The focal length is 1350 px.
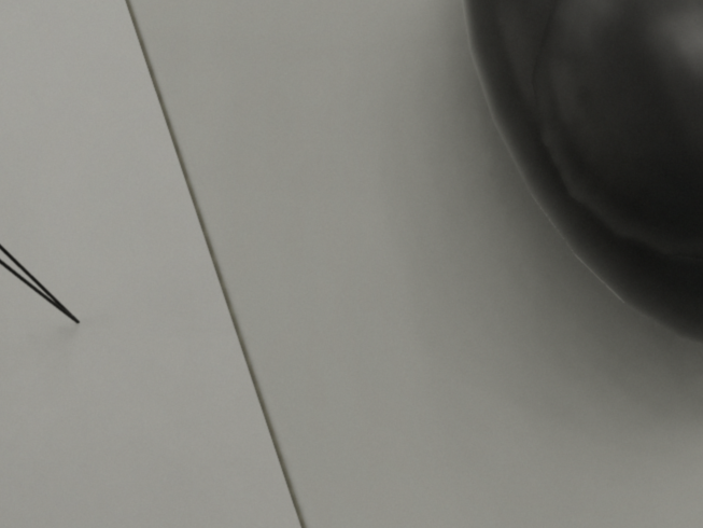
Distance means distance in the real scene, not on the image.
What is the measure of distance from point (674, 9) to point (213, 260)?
0.103 meters

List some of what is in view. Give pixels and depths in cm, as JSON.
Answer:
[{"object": "mouse", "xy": [692, 141], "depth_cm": 20.5}]

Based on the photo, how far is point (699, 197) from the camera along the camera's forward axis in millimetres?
207

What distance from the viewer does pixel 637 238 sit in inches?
8.46

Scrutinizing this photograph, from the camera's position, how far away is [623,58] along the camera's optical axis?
0.210m

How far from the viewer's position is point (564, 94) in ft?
0.707

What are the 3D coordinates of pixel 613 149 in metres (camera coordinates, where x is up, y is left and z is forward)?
(0.018, -0.041, 0.211)

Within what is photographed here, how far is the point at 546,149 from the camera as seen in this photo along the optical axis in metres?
0.223

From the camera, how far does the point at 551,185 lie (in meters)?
0.225

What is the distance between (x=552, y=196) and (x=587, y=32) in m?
0.029

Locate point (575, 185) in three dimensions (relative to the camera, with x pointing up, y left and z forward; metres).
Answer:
(0.013, -0.037, 0.218)

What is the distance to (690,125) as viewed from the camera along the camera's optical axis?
0.674 ft

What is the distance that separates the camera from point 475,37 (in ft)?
0.775
